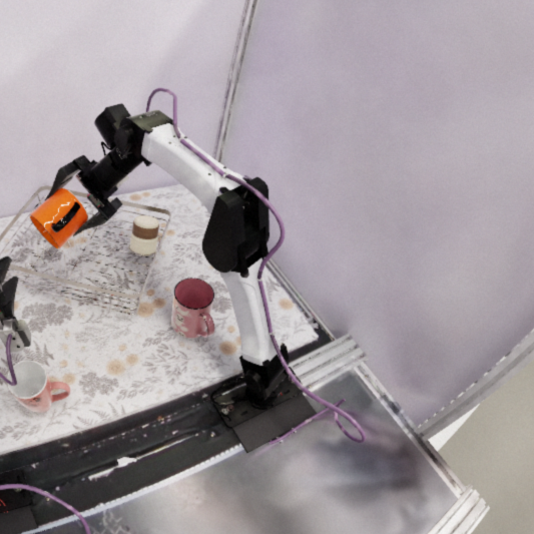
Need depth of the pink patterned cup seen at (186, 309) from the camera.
about 76.3 centimeters
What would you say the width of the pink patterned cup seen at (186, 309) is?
about 8.7 centimeters
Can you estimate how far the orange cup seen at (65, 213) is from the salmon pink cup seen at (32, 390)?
about 36.8 centimeters
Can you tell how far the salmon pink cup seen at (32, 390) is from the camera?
about 63.2 centimeters
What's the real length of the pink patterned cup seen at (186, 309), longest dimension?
about 13.7 centimeters
